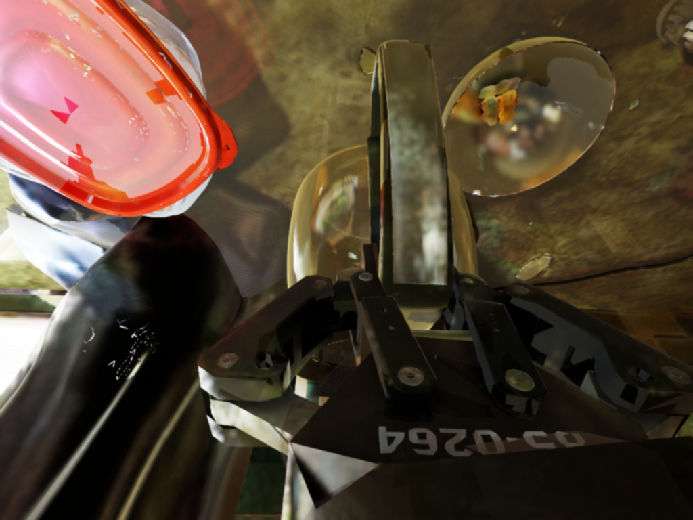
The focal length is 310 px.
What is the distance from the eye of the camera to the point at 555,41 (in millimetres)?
189

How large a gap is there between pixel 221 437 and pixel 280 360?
0.030 m

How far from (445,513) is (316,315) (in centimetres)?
8.9

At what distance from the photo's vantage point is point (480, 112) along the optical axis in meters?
0.282

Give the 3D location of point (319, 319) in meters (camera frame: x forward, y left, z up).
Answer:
(0.123, 0.011, -0.024)

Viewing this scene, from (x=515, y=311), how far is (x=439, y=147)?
74mm

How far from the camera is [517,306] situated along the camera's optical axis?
0.392 feet

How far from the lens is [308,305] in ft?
0.356

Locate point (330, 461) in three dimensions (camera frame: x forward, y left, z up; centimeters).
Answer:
(5.2, 0.3, -3.4)

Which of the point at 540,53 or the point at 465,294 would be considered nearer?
the point at 465,294

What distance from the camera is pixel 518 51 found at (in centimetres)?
19.4

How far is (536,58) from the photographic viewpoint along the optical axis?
0.237m

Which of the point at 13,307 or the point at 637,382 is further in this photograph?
the point at 13,307

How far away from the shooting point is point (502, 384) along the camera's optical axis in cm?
7.2

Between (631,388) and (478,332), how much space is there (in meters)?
0.038

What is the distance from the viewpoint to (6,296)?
51.4cm

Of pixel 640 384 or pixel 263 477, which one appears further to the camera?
pixel 263 477
